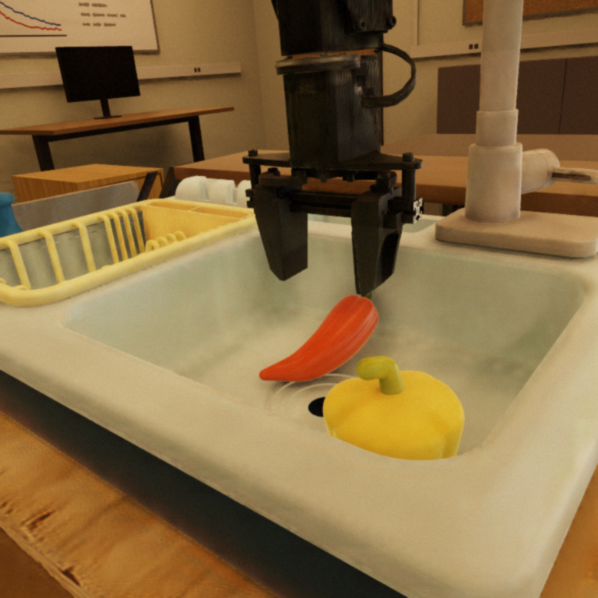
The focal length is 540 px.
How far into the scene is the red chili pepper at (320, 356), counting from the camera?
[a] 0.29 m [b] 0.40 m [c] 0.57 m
[a] 0.29 m
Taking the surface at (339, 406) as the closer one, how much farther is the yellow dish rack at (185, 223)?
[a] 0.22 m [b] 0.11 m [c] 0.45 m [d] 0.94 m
[a] 0.22 m
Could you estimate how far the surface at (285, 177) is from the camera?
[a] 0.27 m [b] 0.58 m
[a] 0.27 m
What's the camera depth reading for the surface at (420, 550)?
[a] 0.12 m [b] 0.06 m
[a] 0.12 m
